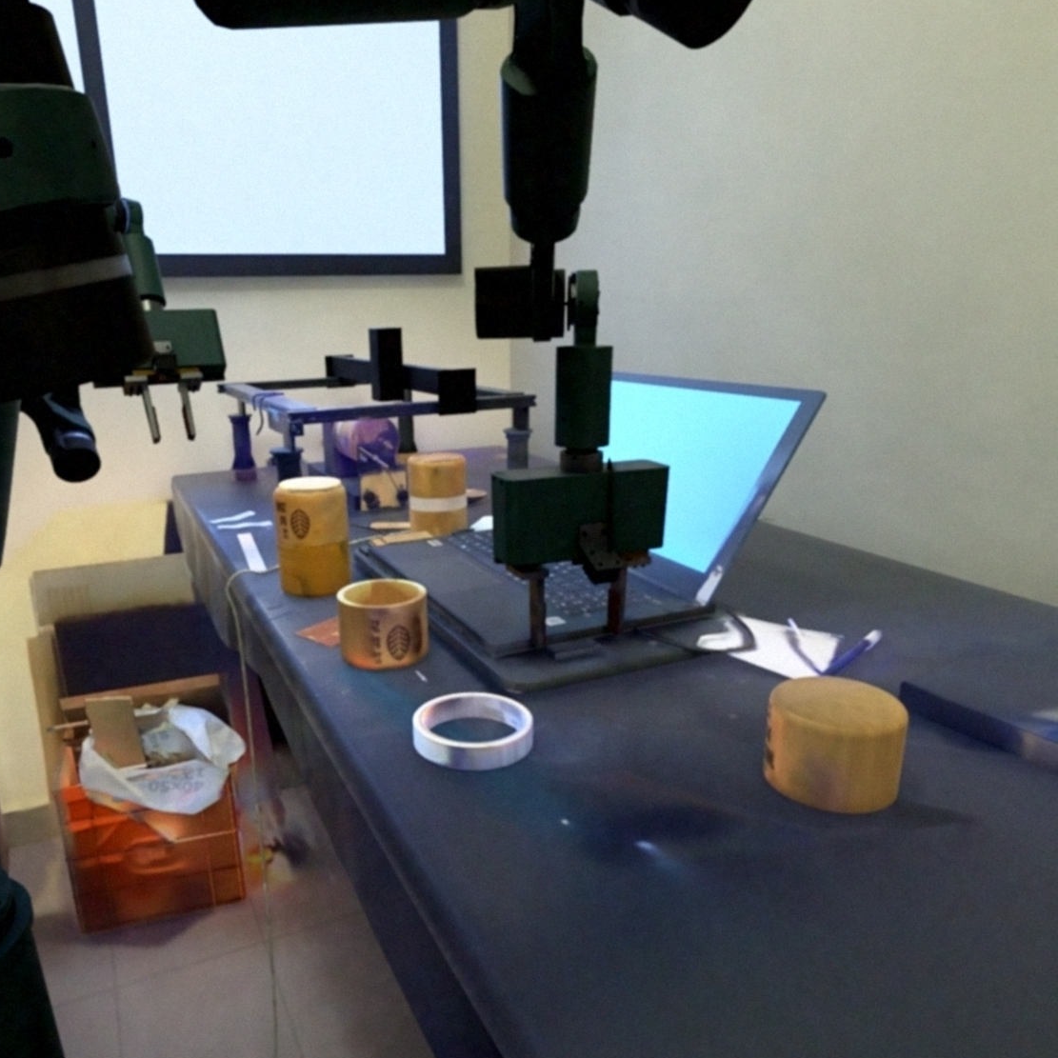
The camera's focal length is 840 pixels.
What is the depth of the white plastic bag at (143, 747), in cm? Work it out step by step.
Physical span ≈ 17.1 cm
Edge pixels: (133, 801), (151, 708)
Apparent span = √((151 - 133)² + (801 - 708)²) = 95 px
Distance = focal length · physical span / apparent span = 840 · 17.1 / 95 = 151.2 cm
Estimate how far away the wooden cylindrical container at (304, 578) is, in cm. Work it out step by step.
Physical span ≈ 8.5 cm
Edge pixels: (279, 571), (350, 566)
Apparent span = √((350 - 279)² + (571 - 566)²) = 71 px
Distance = focal length · physical span / apparent span = 840 · 8.5 / 71 = 100.6 cm
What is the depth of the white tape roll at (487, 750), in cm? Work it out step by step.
Physical span ≈ 9.1 cm
Edge pixels: (413, 731), (533, 731)
Apparent span = 533 - 413 = 120 px
Distance = focal length · physical span / apparent span = 840 · 9.1 / 120 = 63.7 cm
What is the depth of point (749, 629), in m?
0.816
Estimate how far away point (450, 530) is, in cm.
121.2
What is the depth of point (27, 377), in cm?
25.5
